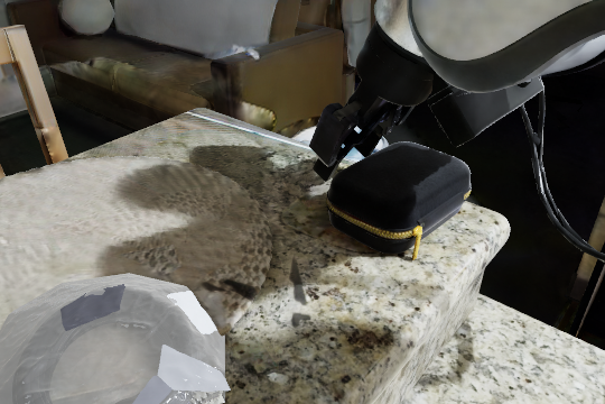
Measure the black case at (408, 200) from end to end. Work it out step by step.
Real span ≈ 11.5 cm
Opposite edges: (344, 168), (448, 220)
Span in pixels = √((448 − 344)² + (220 − 168)²) = 116 px
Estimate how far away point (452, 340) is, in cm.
54.6
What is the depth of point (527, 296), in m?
1.825
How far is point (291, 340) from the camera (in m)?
0.396
